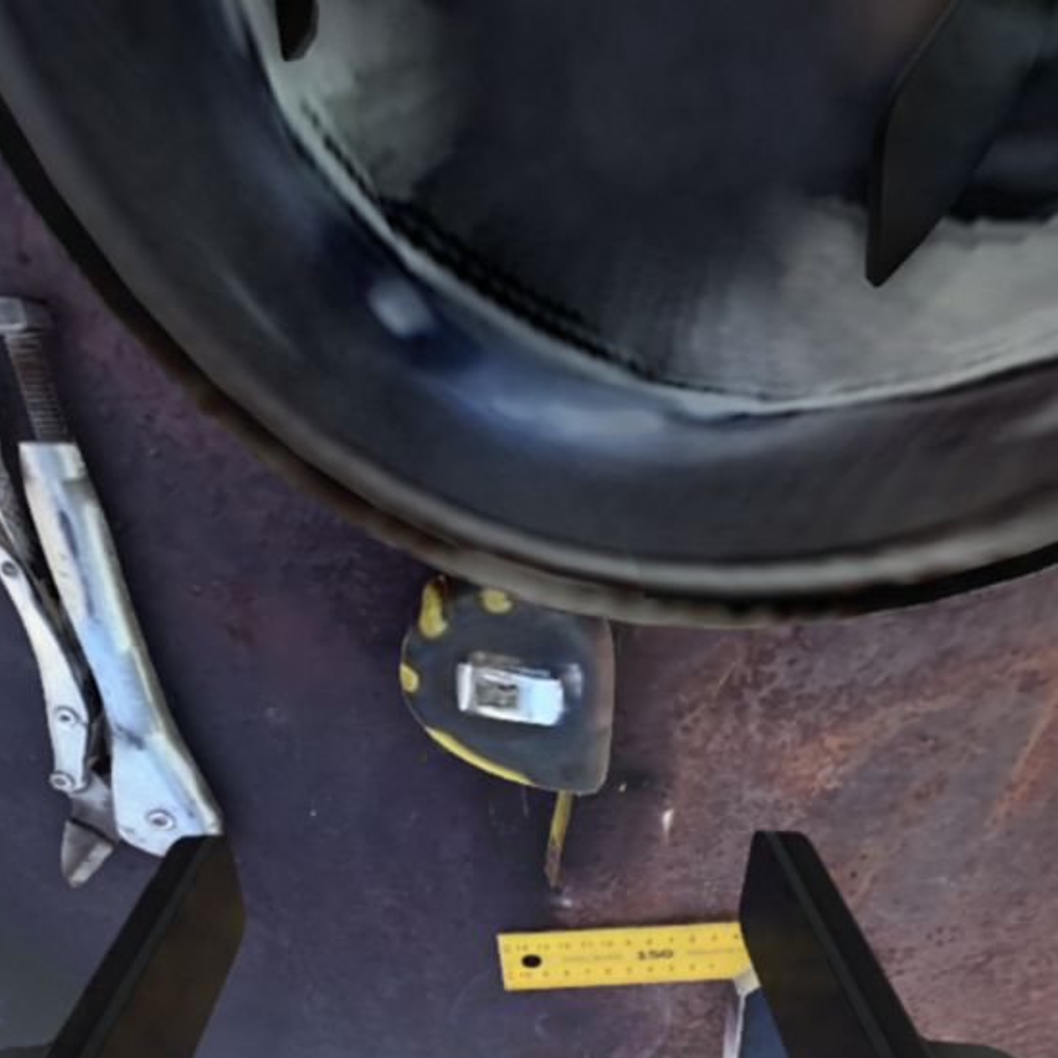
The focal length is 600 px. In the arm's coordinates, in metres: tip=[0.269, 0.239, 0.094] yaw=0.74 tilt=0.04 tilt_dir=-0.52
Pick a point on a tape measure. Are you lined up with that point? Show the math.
Tape measure: pixel (483, 649)
Where the gripper would land: (494, 606)
Error right in the image: about -0.003 m
Error up in the image: about -0.015 m
Image right, in the arm's axes = (cos(yaw), sin(yaw)) = (cos(0.74), sin(0.74)) = (0.738, 0.674)
Image up, in the arm's axes = (-sin(yaw), cos(yaw)) = (-0.674, 0.738)
Move = error right * image right + error up * image up = -0.003 * (0.738, 0.674) + (-0.015) * (-0.674, 0.738) = (0.008, -0.013) m
New position = tip + move = (0.269, 0.239) + (0.008, -0.013) = (0.277, 0.226) m
Length of the move = sqrt(0.008^2 + (-0.013)^2) = 0.015 m
Lined up (within 0.02 m)? 0.015 < 0.02, so yes
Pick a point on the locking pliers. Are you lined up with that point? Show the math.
Locking pliers: pixel (70, 576)
Where the gripper would land: (494, 606)
Error right in the image: about -0.132 m
Error up in the image: about 0.002 m
Image right, in the arm's axes = (cos(yaw), sin(yaw)) = (cos(0.74), sin(0.74)) = (0.738, 0.674)
Image up, in the arm's axes = (-sin(yaw), cos(yaw)) = (-0.674, 0.738)
Move = error right * image right + error up * image up = -0.132 * (0.738, 0.674) + 0.002 * (-0.674, 0.738) = (-0.099, -0.087) m
New position = tip + move = (0.269, 0.239) + (-0.099, -0.087) = (0.170, 0.152) m
Length of the move = sqrt((-0.099)^2 + (-0.087)^2) = 0.132 m
Lined up (within 0.02 m)? 0.132 >= 0.02, so no
